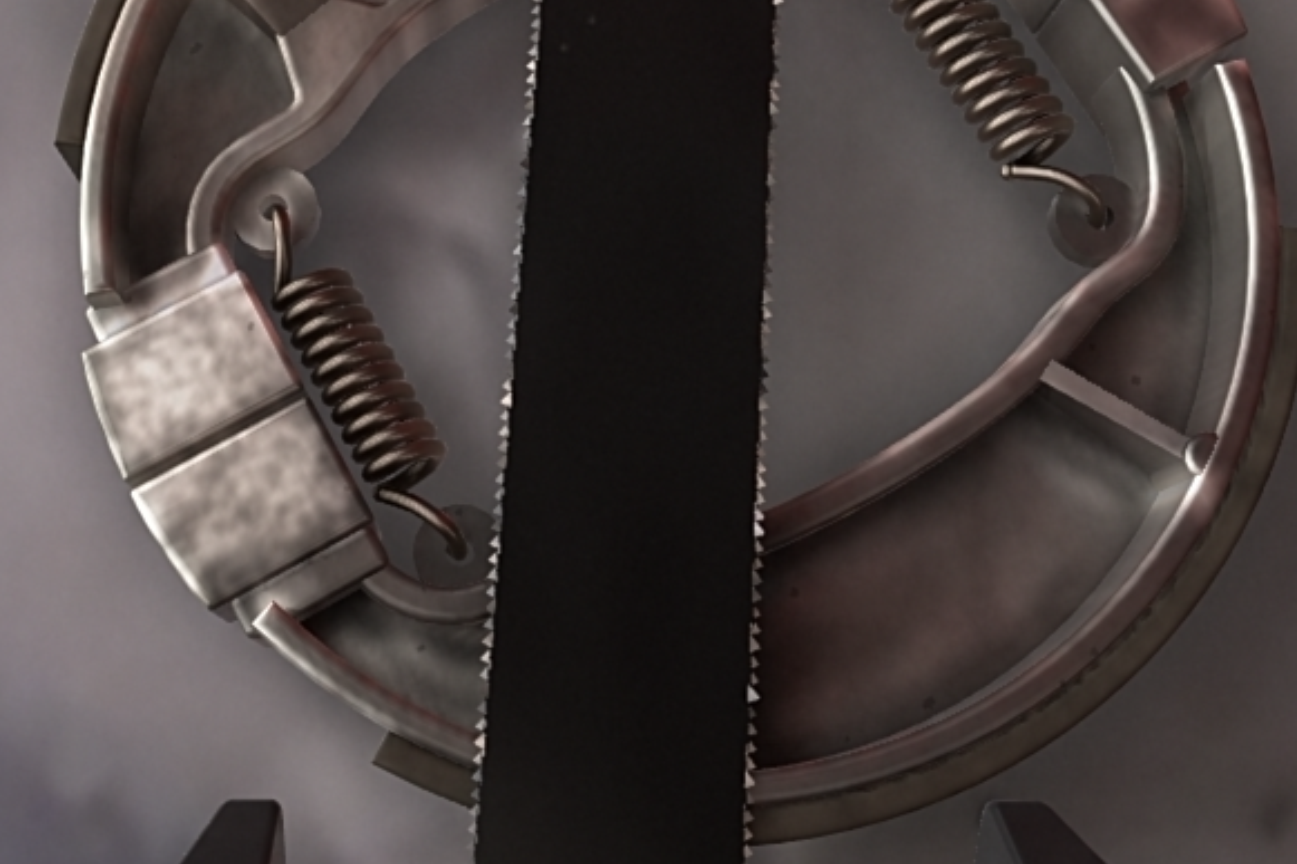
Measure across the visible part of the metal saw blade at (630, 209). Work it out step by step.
Physical size: about 2.3 cm
Opposite edges: (518, 205), (769, 215)
Size in pixels = sqrt((769 - 518)^2 + (215 - 205)^2) = 251 px
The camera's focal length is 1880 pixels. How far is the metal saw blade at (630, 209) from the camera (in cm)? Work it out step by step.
Depth = focal length * physical size / size in pixels = 1880 * 2.3 / 251 = 17.2 cm
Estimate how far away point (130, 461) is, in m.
0.17
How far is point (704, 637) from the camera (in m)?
0.16
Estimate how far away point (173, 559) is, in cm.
16.8
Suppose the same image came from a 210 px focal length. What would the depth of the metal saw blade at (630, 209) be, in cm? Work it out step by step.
Depth = focal length * physical size / size in pixels = 210 * 2.3 / 251 = 1.9 cm
